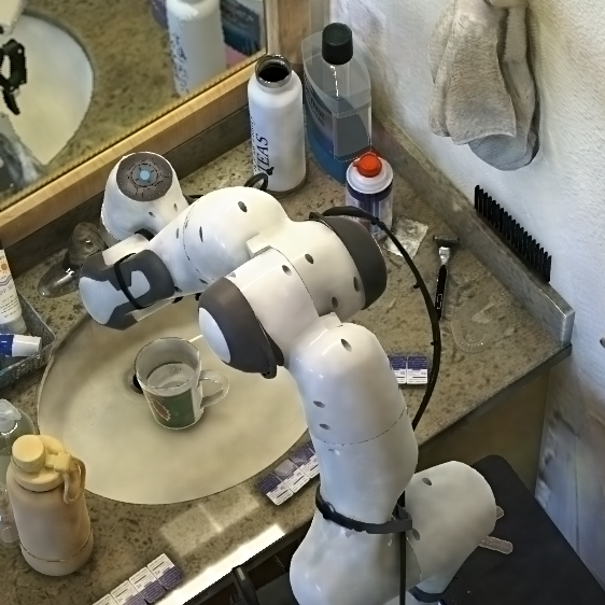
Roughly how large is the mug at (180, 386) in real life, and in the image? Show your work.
Physical span ≈ 12.8 cm
Endpoints: (144, 346), (203, 411)
Apparent span = sqrt((203 - 144)^2 + (411 - 346)^2) = 88 px
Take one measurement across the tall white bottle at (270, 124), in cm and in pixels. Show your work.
Physical span ≈ 7.3 cm
Endpoints: (250, 126), (303, 123)
Apparent span = sqrt((303 - 250)^2 + (126 - 123)^2) = 53 px
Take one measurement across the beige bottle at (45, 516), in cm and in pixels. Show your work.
Physical span ≈ 9.1 cm
Endpoints: (16, 523), (87, 508)
Apparent span = sqrt((87 - 16)^2 + (523 - 508)^2) = 73 px
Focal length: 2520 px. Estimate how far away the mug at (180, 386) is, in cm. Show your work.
Depth = focal length * physical span / apparent span = 2520 * 12.8 / 88 = 366.5 cm
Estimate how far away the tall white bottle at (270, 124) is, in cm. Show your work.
Depth = focal length * physical span / apparent span = 2520 * 7.3 / 53 = 347.1 cm
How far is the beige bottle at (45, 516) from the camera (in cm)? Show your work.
Depth = focal length * physical span / apparent span = 2520 * 9.1 / 73 = 314.1 cm
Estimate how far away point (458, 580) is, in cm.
324.8
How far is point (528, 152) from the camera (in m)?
3.209
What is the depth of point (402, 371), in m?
3.420
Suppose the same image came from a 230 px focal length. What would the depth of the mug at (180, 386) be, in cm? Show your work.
Depth = focal length * physical span / apparent span = 230 * 12.8 / 88 = 33.5 cm
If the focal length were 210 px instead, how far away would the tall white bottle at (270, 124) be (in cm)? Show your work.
Depth = focal length * physical span / apparent span = 210 * 7.3 / 53 = 28.9 cm
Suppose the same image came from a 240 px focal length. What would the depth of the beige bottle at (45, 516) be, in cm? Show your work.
Depth = focal length * physical span / apparent span = 240 * 9.1 / 73 = 29.9 cm
